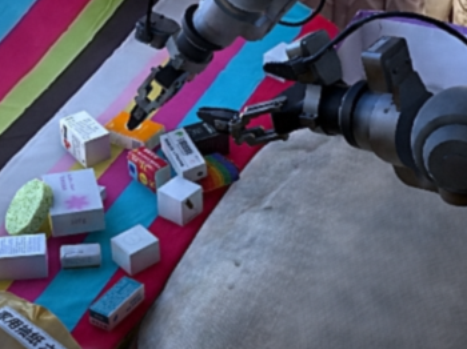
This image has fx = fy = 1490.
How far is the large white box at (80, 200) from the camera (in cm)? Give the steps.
Actual size ~ 6.3 cm
Edge pixels: (50, 205), (101, 198)
Size in the image = sqrt((101 - 50)**2 + (205 - 198)**2) = 51 px
Depth = focal length * actual size / size in the image = 1490 * 6.3 / 51 = 184.1 cm
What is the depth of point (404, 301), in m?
1.69
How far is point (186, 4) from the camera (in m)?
2.34
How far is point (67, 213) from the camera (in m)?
1.83
